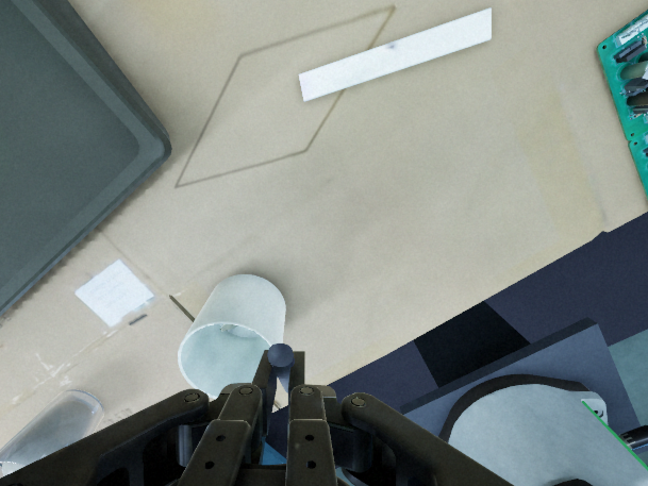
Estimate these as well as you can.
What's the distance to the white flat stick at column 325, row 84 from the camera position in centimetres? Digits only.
24.7
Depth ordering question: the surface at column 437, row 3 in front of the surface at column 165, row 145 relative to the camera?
No
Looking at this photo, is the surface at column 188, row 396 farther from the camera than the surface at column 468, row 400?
No
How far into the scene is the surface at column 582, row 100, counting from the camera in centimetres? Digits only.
27.1
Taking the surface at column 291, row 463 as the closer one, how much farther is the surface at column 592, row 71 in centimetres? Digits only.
19.5
